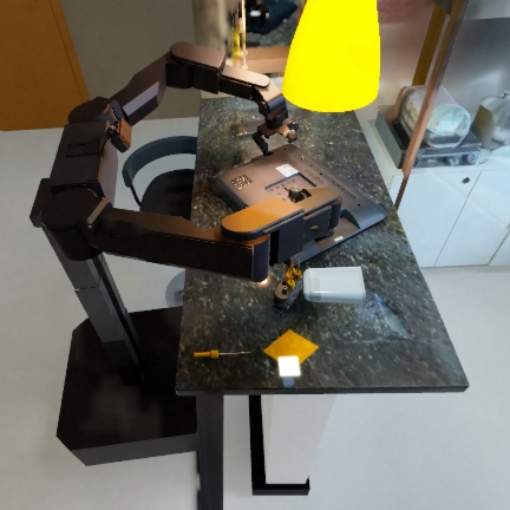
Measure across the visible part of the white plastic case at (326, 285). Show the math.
Real size ~ 14.2 cm
Edge pixels: (303, 285), (364, 285)
Apparent size = 364 - 303 = 61 px
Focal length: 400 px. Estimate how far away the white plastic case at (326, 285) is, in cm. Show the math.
Distance from the camera = focal length * real size / apparent size = 400 * 14.2 / 61 = 93.1 cm
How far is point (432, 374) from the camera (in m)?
0.845
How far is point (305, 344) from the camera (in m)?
0.912
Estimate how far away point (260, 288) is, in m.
1.026
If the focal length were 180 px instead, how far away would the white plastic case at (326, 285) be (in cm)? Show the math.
Distance from the camera = focal length * real size / apparent size = 180 * 14.2 / 61 = 41.9 cm
